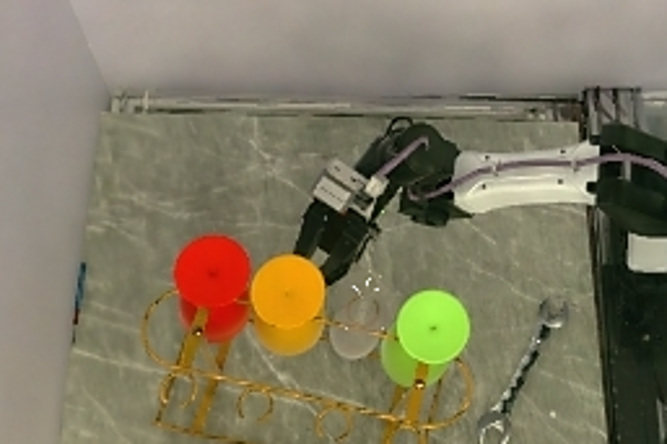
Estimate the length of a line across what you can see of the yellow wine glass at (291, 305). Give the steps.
Actual span ≈ 7.2 cm
Edges: (252, 305), (324, 305)
Apparent span = 324 - 252 = 72 px
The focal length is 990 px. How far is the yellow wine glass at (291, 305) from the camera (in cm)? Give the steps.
Depth = focal length × actual span / apparent span = 990 × 7.2 / 72 = 99.0 cm
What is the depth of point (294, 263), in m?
1.024
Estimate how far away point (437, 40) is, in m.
1.372
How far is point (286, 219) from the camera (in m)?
1.382
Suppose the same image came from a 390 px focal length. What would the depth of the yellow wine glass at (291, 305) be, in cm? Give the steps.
Depth = focal length × actual span / apparent span = 390 × 7.2 / 72 = 39.0 cm
